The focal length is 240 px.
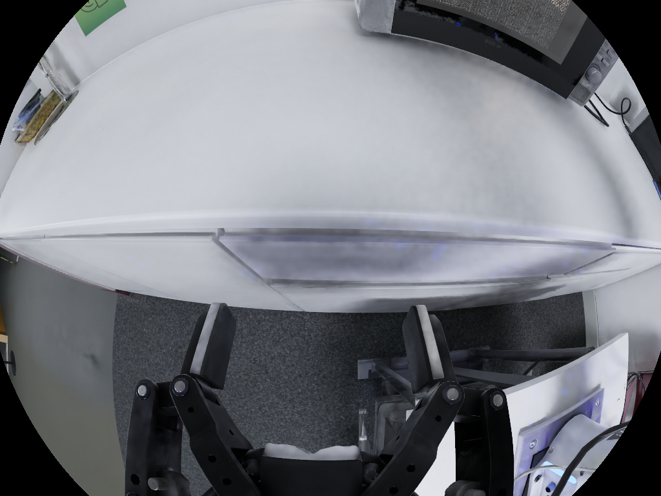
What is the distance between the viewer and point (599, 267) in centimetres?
28.8

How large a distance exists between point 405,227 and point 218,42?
0.393 meters

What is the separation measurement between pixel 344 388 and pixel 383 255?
86.4 cm

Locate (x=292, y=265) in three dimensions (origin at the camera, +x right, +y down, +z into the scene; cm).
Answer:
(-4.4, 2.0, 27.0)

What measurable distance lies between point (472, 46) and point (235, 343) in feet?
3.868

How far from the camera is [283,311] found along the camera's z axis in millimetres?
987

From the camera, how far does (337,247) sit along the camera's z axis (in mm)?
212

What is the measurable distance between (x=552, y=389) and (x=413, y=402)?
255 millimetres

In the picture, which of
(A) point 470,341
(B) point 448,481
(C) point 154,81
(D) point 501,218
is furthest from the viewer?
(A) point 470,341

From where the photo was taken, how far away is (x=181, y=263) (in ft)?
0.916

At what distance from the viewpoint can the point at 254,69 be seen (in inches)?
7.85

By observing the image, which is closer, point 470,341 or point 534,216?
point 534,216

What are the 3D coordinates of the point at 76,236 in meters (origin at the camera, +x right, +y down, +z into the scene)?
(-0.386, -0.018, 0.214)

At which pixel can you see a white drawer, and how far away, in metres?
(598,267), 0.282 metres

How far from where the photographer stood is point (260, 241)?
202mm

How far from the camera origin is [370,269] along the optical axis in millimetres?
281

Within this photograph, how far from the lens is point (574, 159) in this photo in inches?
6.47

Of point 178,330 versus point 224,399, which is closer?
point 224,399
